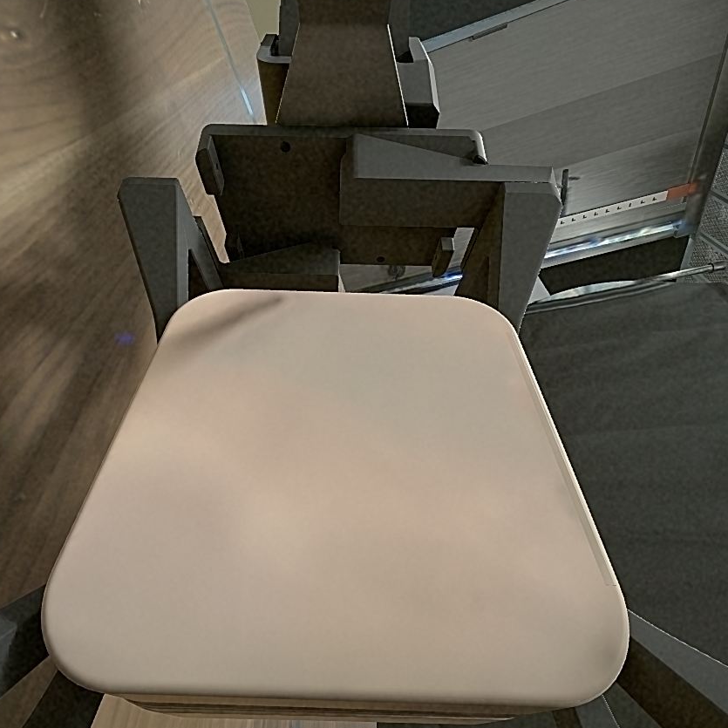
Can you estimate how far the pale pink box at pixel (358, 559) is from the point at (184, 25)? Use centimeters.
48.8 cm

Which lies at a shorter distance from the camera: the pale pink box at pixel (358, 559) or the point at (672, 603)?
the pale pink box at pixel (358, 559)

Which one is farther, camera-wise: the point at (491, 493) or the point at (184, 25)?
the point at (184, 25)

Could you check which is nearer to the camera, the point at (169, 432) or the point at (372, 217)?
the point at (169, 432)

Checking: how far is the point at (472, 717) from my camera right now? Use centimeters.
7.7 cm

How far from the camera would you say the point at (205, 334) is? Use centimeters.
10.5 cm

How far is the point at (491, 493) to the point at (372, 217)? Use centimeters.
10.5 cm

